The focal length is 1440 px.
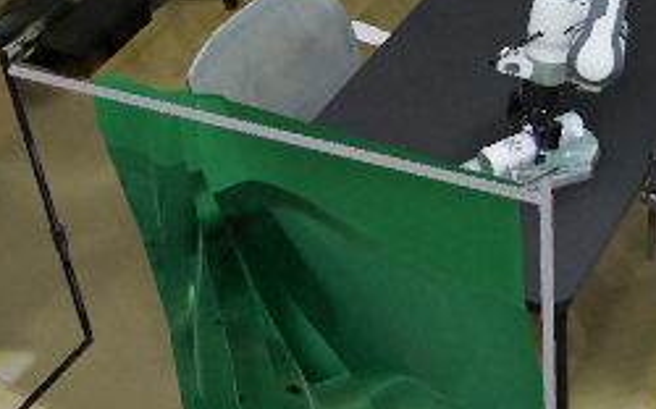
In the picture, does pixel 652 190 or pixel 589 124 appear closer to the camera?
pixel 652 190

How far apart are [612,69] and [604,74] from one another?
0.054 ft

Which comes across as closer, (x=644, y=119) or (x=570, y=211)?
(x=570, y=211)

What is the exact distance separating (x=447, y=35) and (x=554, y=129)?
0.580 m

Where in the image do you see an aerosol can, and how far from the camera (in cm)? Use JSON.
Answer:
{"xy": [515, 150], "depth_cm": 270.0}

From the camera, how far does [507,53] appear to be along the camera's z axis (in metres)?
2.620

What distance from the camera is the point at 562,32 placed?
255.4 centimetres

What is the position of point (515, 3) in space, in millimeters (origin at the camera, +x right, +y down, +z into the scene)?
(424, -453, 3213)

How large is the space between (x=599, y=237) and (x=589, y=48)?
14.17 inches

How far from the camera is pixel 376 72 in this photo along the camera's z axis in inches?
120.91

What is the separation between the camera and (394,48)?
313.1cm

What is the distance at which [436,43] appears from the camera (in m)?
3.129

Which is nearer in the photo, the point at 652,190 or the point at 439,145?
the point at 652,190

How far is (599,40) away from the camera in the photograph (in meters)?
2.461

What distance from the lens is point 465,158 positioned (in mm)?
2817

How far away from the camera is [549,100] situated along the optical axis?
264.2cm

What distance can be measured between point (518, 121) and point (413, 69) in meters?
0.402

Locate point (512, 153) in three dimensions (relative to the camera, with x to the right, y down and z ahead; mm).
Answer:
(350, -96, 2698)
